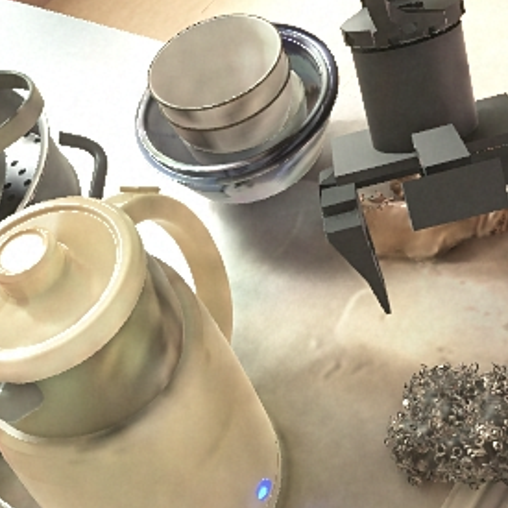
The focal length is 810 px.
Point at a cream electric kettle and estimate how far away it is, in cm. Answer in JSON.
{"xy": [54, 324], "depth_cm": 38.3}
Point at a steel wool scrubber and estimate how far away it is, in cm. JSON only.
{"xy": [446, 407], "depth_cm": 52.0}
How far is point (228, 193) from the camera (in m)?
0.67
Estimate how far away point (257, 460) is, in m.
0.51
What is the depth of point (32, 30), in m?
1.01
